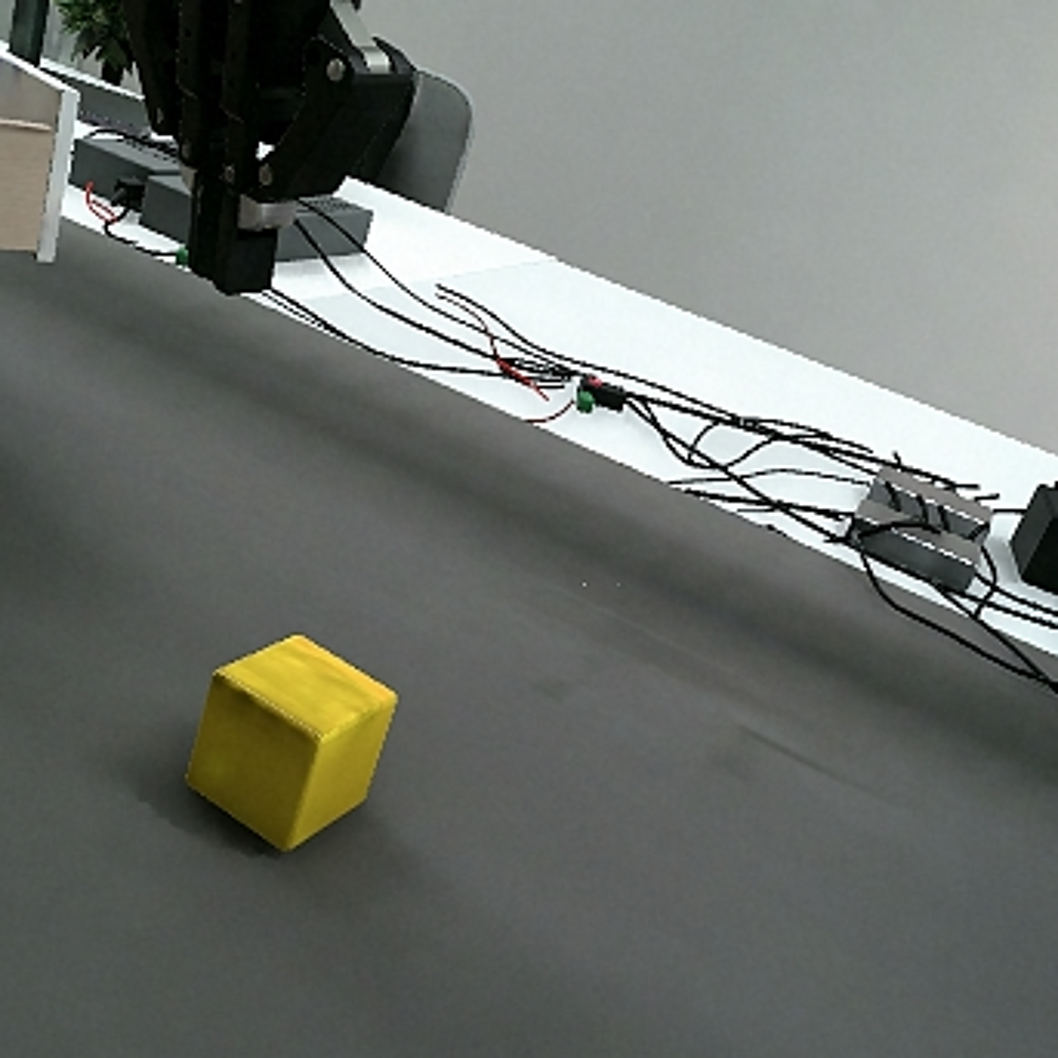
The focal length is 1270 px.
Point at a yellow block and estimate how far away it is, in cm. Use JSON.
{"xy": [291, 698], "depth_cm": 44.2}
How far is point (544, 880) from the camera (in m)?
0.47
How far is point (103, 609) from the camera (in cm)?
55.8
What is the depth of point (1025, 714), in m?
0.75
